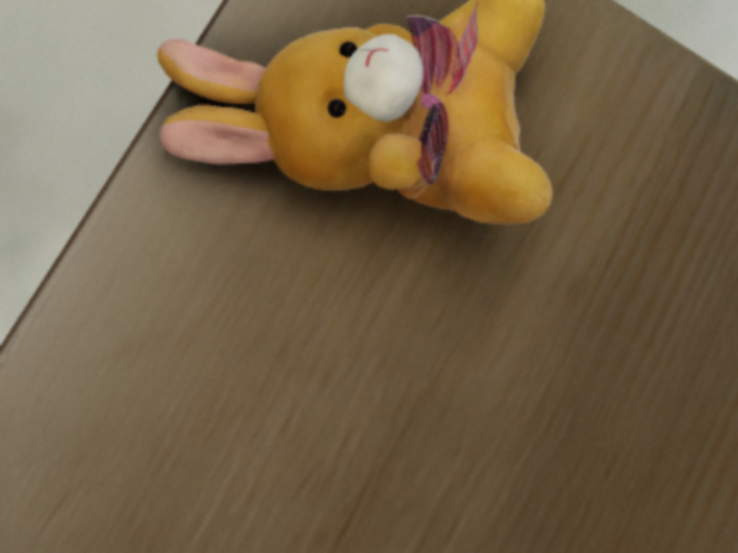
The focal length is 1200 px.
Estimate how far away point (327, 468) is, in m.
0.26
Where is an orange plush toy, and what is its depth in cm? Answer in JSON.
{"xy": [419, 106], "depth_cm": 25.4}
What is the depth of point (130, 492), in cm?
24.8
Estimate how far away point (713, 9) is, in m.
1.17
